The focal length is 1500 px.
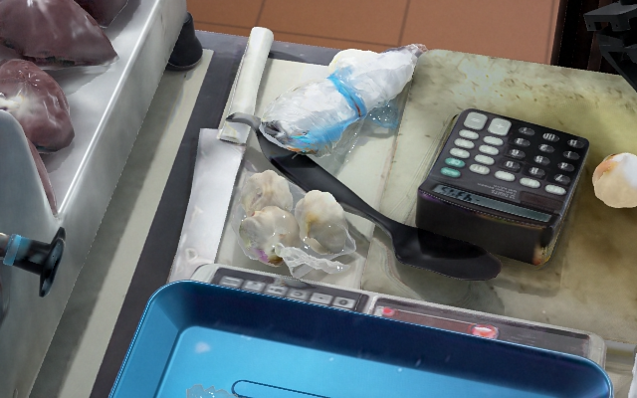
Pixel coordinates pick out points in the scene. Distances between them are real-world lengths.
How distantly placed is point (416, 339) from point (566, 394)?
10.7 cm

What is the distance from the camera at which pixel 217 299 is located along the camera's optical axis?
3.446ft

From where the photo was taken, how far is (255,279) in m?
1.15

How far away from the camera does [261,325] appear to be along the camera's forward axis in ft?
3.42

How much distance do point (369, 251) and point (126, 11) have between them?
0.948ft

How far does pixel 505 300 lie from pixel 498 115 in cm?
18.8

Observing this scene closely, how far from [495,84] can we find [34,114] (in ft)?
1.38

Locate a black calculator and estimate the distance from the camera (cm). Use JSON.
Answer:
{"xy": [532, 176], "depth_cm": 121.5}

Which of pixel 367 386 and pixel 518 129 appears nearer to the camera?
pixel 367 386

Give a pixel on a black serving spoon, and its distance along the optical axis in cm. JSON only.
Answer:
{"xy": [438, 251], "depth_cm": 118.8}

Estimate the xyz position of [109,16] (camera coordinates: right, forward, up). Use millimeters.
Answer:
(-170, 1225, 149)

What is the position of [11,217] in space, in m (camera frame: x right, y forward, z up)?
(-0.206, 1.008, -0.012)

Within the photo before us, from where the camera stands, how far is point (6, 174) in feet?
3.28

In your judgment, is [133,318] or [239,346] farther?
[133,318]

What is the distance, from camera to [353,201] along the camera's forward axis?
3.999 ft

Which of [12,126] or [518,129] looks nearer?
[12,126]

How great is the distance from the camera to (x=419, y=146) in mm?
1273

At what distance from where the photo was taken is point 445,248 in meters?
1.19

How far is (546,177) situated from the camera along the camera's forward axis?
121.5 centimetres
